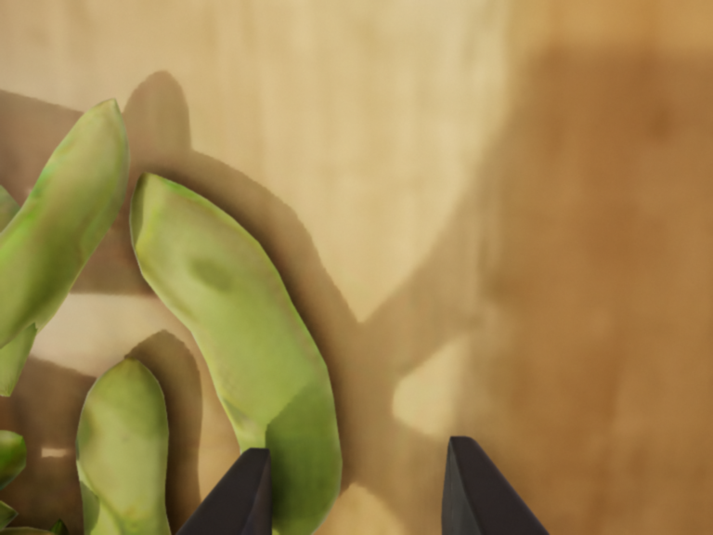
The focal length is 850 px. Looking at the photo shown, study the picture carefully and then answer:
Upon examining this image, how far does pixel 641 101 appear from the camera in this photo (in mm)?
107

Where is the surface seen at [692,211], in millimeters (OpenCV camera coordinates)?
(44, -7, 111)

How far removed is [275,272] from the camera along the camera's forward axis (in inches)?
4.33

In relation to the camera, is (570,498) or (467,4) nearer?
(467,4)

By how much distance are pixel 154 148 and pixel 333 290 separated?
0.031 metres

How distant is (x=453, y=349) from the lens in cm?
11.9

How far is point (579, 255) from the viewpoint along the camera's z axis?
0.373 ft

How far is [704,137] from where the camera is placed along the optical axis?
0.108 metres

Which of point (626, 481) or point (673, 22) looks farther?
point (626, 481)

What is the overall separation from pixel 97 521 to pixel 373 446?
0.041 metres

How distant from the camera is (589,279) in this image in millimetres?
115

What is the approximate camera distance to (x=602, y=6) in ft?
0.340

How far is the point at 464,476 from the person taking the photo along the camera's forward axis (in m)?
0.094

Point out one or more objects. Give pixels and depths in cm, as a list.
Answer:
- green bean pod (139, 450): 11.7 cm

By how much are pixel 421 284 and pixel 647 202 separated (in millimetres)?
31

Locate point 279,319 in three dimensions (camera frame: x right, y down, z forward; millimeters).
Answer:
(-10, 7, 109)

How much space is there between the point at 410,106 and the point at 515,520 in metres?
0.053

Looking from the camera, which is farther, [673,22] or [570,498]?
[570,498]
